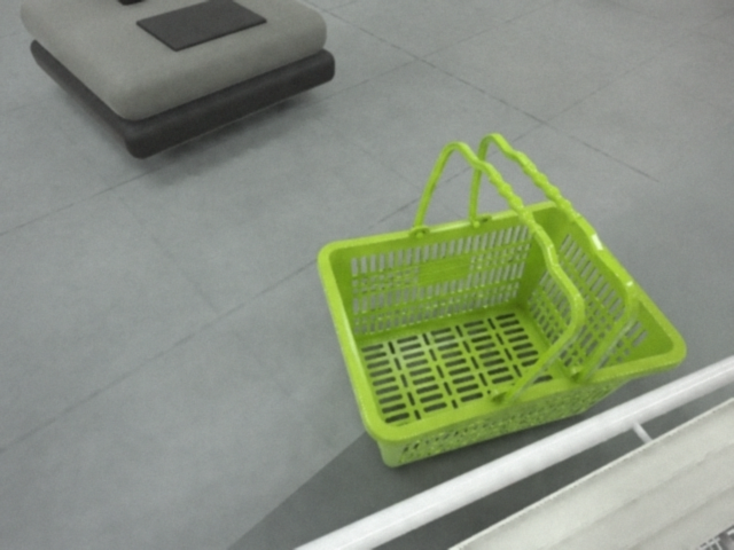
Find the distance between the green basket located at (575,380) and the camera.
480 mm

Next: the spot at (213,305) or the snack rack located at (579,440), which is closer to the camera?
the snack rack located at (579,440)

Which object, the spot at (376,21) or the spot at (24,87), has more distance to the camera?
the spot at (376,21)

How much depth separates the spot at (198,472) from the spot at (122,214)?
292 mm

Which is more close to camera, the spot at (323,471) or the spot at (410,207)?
the spot at (323,471)

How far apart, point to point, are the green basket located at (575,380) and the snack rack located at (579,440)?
260 mm

